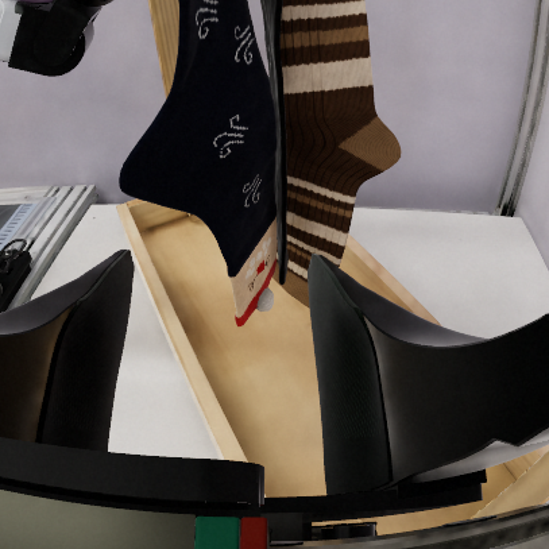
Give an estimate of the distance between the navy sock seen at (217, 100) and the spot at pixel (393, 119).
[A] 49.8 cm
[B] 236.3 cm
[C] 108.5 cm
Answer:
A
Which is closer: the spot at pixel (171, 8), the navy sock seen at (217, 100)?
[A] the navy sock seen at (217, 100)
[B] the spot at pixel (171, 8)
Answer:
A
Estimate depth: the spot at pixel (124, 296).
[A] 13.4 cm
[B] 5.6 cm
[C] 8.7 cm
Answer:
A
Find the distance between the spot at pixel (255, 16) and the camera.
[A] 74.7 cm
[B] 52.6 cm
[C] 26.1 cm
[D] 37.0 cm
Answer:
B
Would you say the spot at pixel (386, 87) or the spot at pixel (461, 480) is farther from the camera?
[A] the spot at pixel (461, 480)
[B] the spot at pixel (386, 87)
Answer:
B
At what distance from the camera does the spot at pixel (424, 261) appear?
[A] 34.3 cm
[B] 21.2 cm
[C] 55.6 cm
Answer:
C
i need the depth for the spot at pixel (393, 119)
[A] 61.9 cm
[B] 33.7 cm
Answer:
A
